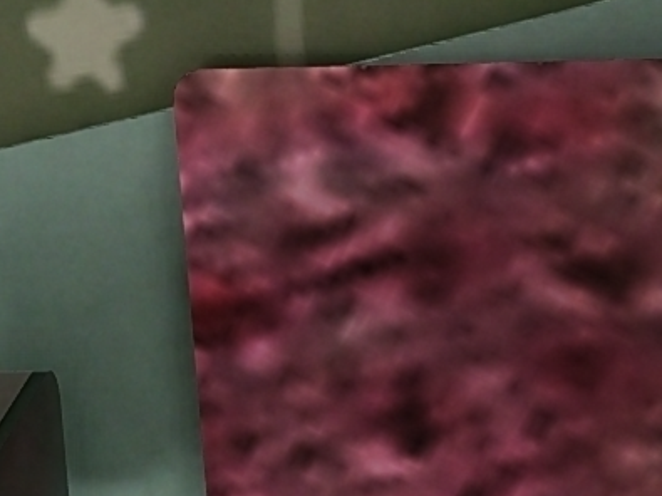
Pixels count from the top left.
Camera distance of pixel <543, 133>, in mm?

156 mm

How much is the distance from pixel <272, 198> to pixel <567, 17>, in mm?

36 mm

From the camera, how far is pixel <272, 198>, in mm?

159 mm

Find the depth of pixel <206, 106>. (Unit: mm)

156 mm

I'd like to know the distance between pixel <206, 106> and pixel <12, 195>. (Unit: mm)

24 mm

